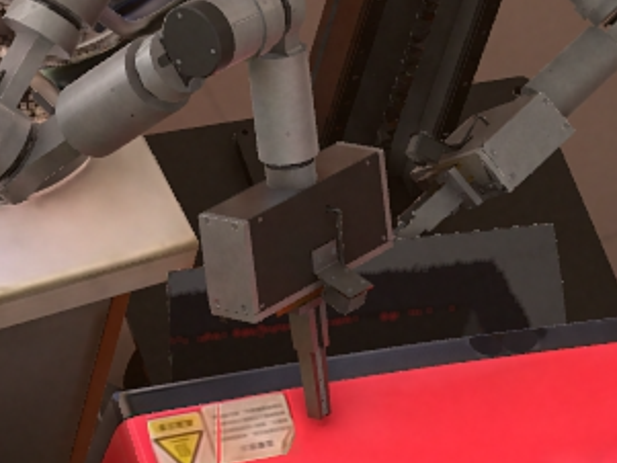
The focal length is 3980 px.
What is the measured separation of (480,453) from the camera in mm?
2945

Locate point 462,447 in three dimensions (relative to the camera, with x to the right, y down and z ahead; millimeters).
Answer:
(114, 160, 2946)

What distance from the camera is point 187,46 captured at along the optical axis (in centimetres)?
276.4

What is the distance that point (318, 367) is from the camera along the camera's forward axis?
291.8 centimetres

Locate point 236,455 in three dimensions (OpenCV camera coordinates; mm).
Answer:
(-52, 164, 2910)

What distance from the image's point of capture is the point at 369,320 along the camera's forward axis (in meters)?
3.19

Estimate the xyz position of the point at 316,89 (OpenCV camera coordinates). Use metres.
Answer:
(0.008, -0.138, 3.865)

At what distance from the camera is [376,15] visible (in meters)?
3.62

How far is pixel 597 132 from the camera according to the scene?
4.50 meters

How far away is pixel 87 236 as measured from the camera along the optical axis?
3366 mm

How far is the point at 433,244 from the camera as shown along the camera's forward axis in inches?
126.10

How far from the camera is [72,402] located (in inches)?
142.08
